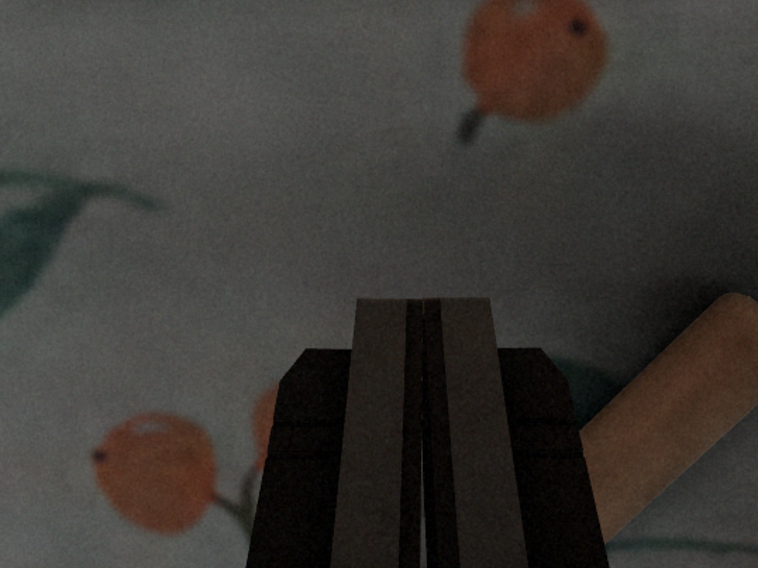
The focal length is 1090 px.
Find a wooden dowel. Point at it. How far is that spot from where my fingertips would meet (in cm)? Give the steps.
Where the fingertips would meet: pixel (422, 410), depth ≈ 11.0 cm
Wooden dowel: pixel (658, 420), depth ≈ 17.7 cm
Forward = object depth - fingertip depth = 17.7 - 11.0 = 6.7 cm
Right of the fingertips ≈ 3.9 cm
Down from the fingertips ≈ 1.5 cm
Total distance = √(forward² + right² + down²) = √(6.7² + 3.9² + 1.5²) = 7.9 cm
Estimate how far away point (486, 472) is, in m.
0.088
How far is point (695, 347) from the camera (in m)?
0.176
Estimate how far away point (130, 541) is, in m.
0.201
